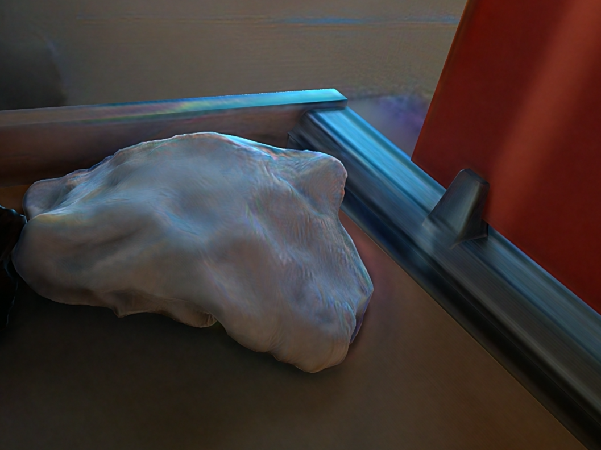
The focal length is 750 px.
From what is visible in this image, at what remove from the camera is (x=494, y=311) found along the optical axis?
2.497 feet

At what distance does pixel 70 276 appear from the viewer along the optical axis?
617 millimetres

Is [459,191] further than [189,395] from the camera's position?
Yes

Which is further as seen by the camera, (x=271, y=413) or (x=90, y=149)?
(x=90, y=149)

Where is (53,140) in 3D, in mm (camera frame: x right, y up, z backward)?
(-270, 93, -815)

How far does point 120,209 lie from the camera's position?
64.1cm

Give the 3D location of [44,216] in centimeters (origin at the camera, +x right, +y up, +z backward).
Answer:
(-21.6, 0.7, -63.0)

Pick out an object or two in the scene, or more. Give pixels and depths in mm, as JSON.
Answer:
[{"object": "crumpled towel", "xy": [319, 286], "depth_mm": 674}]

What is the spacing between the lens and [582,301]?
0.766 m

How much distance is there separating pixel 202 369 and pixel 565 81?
42.0cm

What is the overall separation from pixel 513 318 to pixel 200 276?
327 millimetres

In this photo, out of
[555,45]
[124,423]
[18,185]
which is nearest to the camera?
[124,423]

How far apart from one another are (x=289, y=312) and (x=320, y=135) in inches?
14.93

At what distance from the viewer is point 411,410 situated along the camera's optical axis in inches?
26.11

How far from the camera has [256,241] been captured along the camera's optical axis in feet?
2.134

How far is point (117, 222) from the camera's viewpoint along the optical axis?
25.06 inches

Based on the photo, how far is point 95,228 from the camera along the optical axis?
24.79 inches

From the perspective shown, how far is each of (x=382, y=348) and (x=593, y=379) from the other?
0.189 metres
